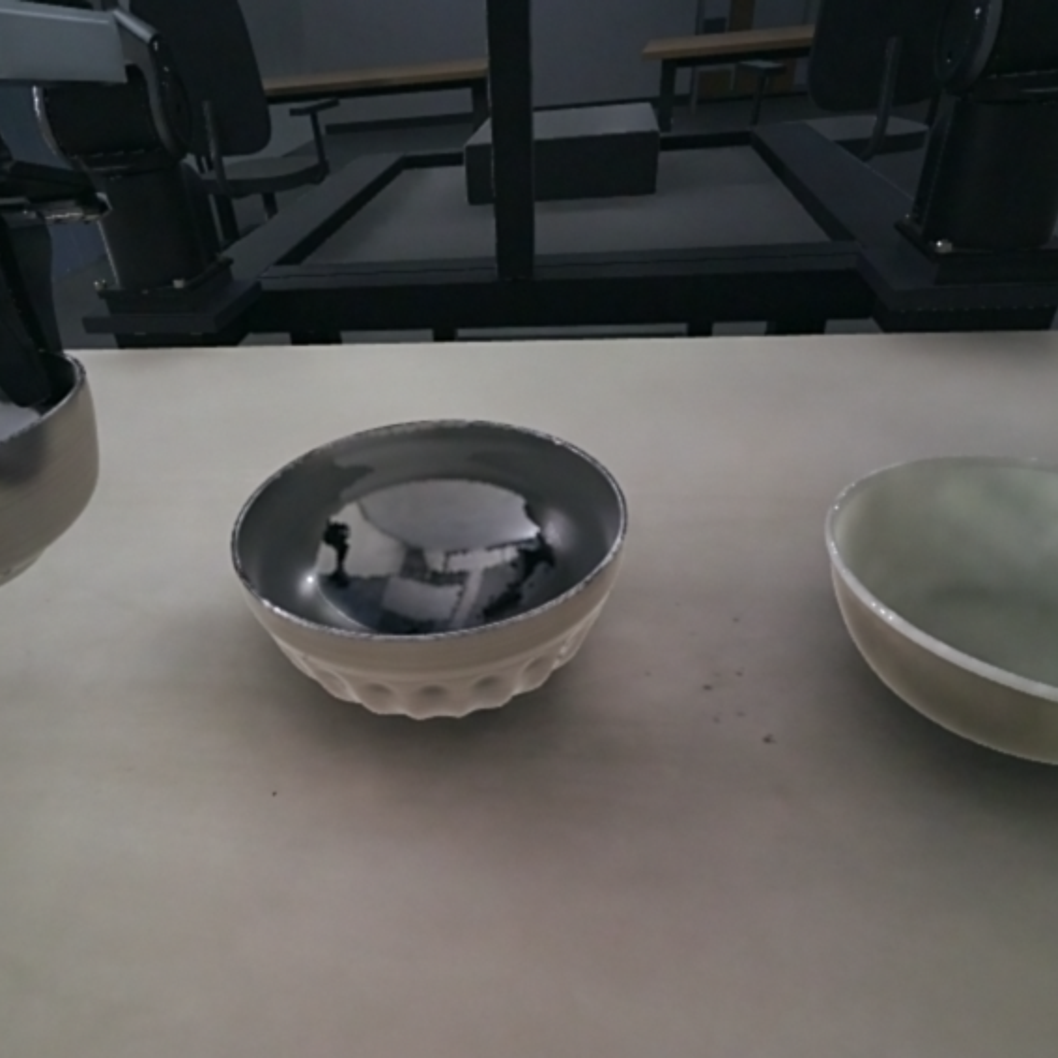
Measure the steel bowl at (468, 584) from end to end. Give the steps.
Actual size ≈ 12.1 cm
Opposite edges: (237, 579), (622, 559)
Size in the image = √((622 − 237)² + (579 − 559)²) = 386 px
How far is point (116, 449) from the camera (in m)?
0.48
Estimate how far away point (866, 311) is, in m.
0.59
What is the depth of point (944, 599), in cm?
28.7
